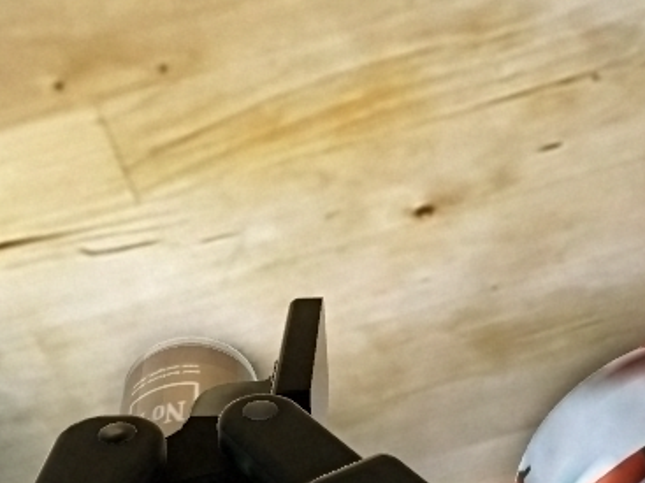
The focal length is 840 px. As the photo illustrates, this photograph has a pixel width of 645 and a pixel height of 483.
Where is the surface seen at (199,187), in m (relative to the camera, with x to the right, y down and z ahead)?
(-0.037, -0.016, 0.258)

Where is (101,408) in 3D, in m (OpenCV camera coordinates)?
(-0.077, 0.058, 0.292)

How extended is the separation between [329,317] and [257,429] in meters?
0.175

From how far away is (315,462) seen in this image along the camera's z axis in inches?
4.06

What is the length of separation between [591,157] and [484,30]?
5.7 cm

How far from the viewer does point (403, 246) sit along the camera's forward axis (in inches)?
10.84

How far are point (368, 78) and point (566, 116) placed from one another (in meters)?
0.064

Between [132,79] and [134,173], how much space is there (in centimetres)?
2.8

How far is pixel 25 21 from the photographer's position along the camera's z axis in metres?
0.231

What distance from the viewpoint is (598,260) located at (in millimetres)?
286

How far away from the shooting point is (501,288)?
287mm

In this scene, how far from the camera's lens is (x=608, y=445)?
0.278 meters

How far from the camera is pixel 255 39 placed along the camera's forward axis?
0.786ft

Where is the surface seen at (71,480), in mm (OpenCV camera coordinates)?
(-30, 29, 100)

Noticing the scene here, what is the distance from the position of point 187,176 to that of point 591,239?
0.136 metres

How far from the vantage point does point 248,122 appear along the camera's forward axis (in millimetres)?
250

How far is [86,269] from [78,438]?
164mm

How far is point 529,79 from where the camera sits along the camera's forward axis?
0.254 metres
